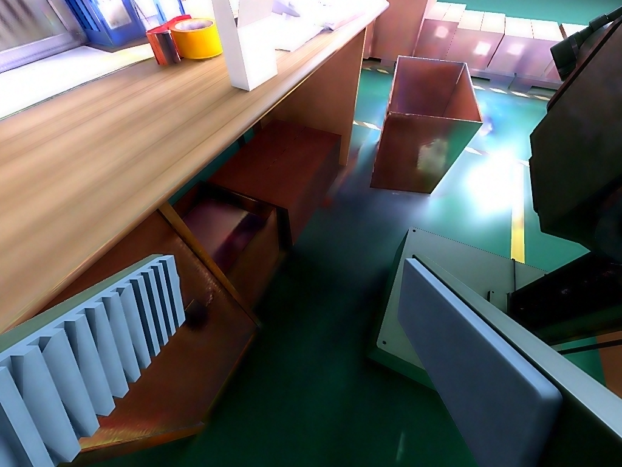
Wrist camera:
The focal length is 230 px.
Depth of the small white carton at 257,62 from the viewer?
452 millimeters.
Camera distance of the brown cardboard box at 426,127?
1024 millimeters.
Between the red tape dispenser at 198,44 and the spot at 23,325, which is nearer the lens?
The spot at 23,325.
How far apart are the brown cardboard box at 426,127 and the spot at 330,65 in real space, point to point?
567 millimeters.
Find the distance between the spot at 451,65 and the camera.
1309 millimeters.
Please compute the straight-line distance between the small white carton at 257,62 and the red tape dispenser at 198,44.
206 millimeters.
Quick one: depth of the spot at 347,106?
1270 millimeters.
